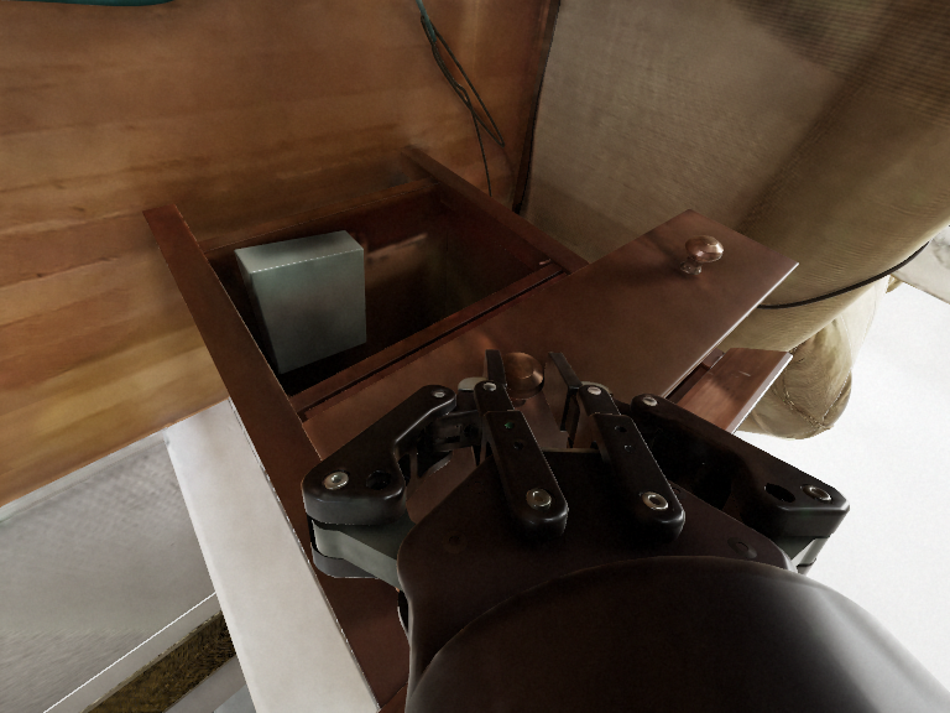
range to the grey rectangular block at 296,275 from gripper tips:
42.5 cm
